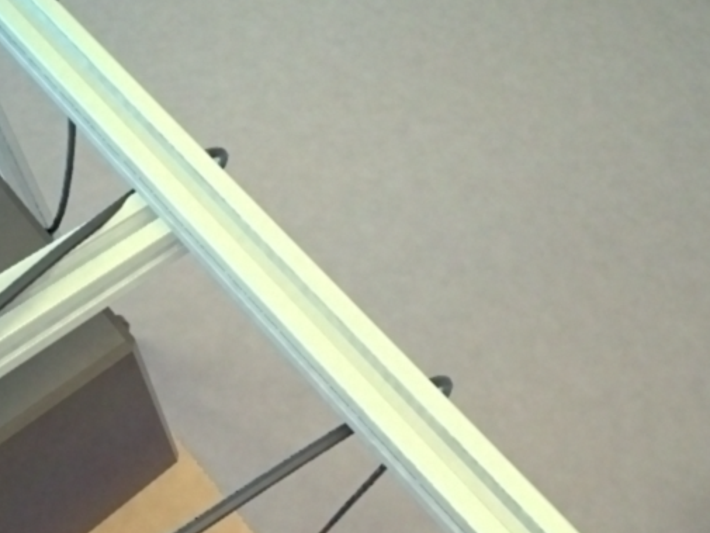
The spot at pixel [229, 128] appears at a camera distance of 39 in.
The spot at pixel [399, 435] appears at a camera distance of 7 in.
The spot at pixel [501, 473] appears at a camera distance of 7 in.
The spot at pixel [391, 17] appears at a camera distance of 45 in.
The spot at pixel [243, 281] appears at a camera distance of 7 in.
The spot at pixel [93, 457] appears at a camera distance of 17 in.
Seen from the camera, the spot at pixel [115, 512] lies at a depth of 22 in.
